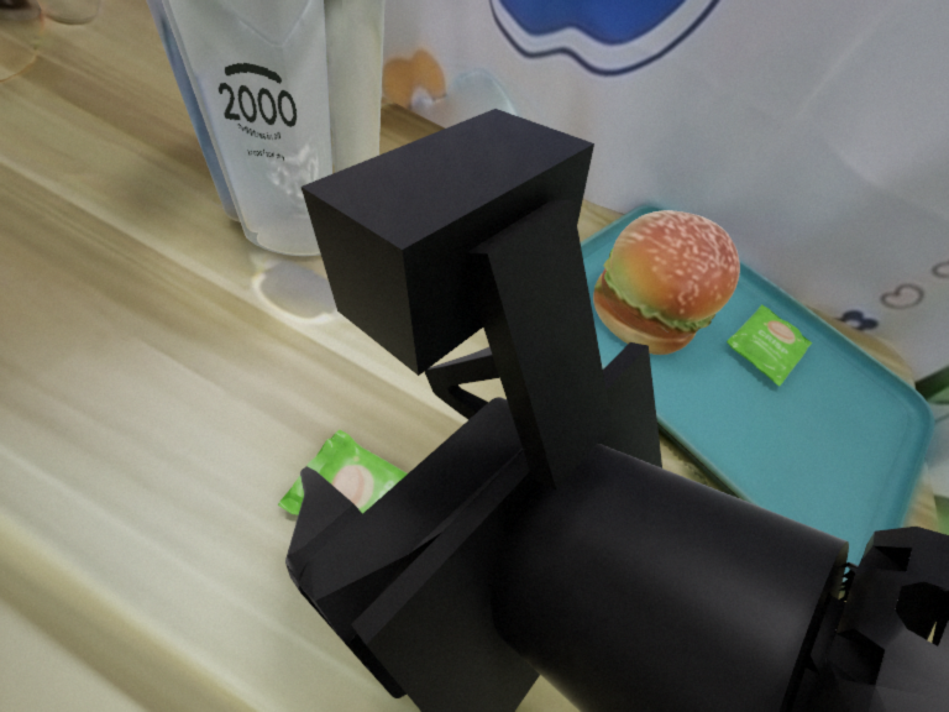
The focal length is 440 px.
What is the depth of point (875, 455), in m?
0.339
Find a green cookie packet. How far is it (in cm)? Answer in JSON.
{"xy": [771, 340], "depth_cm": 36.1}
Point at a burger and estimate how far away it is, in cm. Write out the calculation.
Location: (649, 275)
Opposite edges: (610, 252), (721, 308)
Size in the image = √((721 - 610)² + (308 - 252)²) = 124 px
Actual size ≈ 8.7 cm
Depth = focal length · actual size / size in the image = 440 · 8.7 / 124 = 30.9 cm
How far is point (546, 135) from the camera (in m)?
0.076
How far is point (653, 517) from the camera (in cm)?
8.8
